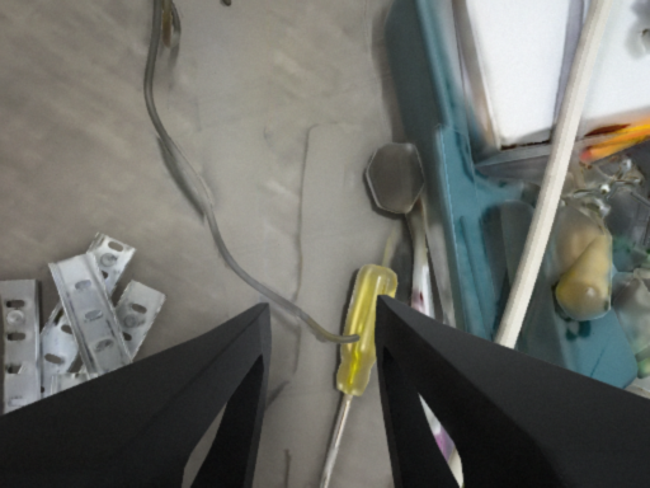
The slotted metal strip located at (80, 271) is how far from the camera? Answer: 163 mm
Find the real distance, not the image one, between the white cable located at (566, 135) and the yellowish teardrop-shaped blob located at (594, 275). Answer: 60 mm
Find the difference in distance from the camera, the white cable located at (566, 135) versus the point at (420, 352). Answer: 99 mm
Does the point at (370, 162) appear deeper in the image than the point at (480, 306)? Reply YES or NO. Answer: YES
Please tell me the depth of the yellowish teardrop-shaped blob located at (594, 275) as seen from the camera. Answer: 169 mm
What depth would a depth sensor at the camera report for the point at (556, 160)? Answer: 162 mm
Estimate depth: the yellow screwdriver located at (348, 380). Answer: 184 mm
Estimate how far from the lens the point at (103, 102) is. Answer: 173 mm
